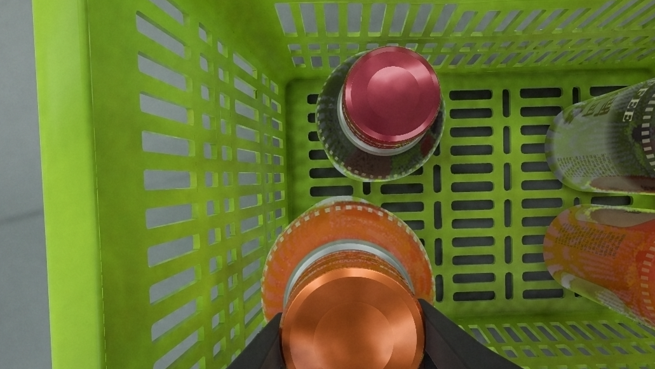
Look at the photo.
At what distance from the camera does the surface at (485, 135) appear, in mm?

268

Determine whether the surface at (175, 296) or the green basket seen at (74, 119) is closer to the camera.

green basket seen at (74, 119)

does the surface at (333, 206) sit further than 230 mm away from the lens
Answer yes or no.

No

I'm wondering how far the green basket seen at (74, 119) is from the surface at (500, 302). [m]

0.280

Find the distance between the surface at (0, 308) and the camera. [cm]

28.4

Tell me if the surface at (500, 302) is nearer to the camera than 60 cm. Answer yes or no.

Yes

